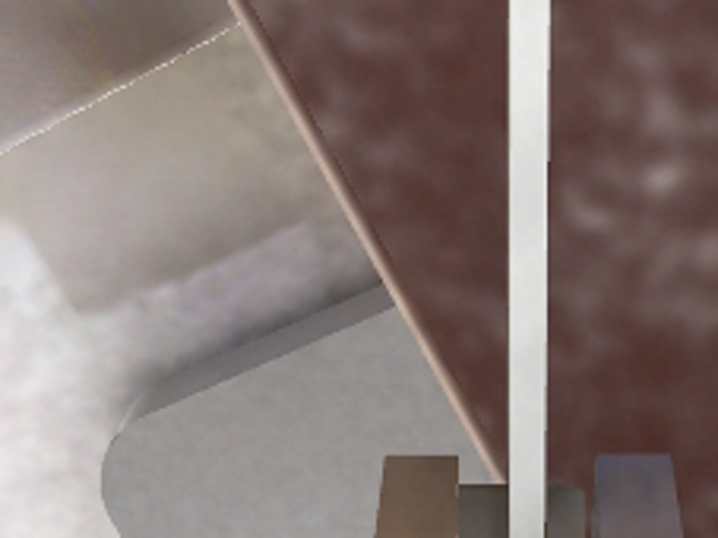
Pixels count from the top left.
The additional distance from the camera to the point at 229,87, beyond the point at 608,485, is 52 centimeters.
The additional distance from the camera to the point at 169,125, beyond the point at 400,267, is 43 centimeters.
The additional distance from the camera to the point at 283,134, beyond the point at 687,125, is 44 centimeters.
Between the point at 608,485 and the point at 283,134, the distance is 53 centimeters.
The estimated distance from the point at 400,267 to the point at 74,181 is 46 centimeters.
